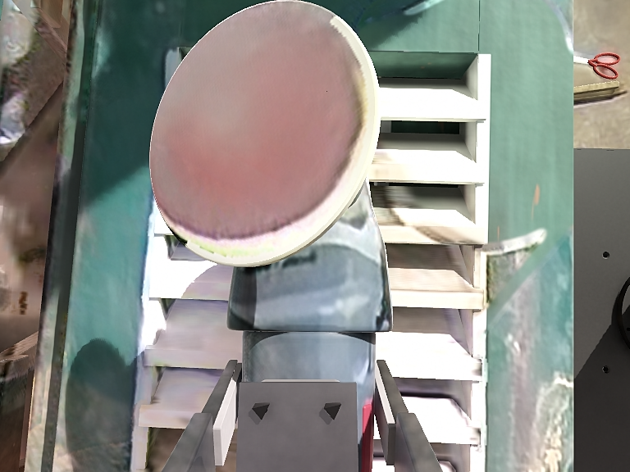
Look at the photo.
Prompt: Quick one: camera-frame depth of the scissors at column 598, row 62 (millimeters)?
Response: Around 1122 mm.

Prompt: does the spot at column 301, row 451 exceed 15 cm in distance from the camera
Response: No.

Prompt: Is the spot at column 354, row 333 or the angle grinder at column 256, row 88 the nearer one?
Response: The angle grinder at column 256, row 88 is nearer the lens.

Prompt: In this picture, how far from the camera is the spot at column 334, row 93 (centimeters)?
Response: About 12.2 cm from the camera.

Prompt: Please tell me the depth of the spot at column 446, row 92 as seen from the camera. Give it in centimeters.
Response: I'd say 27.1 cm.

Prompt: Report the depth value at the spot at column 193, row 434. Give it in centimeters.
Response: It's about 13.4 cm away.

